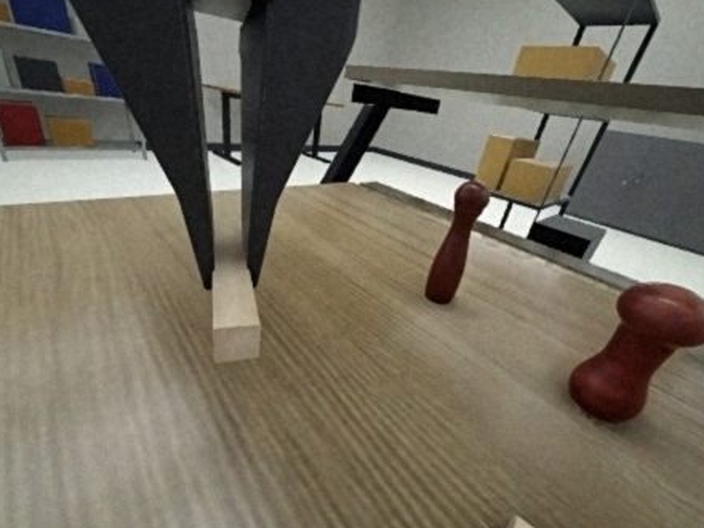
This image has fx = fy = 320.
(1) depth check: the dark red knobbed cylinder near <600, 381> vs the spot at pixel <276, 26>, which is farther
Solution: the dark red knobbed cylinder near <600, 381>
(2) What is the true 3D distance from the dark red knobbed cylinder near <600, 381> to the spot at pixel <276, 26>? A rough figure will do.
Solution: 0.16 m
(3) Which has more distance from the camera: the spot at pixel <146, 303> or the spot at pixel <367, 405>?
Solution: the spot at pixel <146, 303>
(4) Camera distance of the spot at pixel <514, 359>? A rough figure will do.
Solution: 0.16 m
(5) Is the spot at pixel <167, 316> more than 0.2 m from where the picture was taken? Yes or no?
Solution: no
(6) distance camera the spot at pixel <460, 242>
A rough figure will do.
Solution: 0.18 m
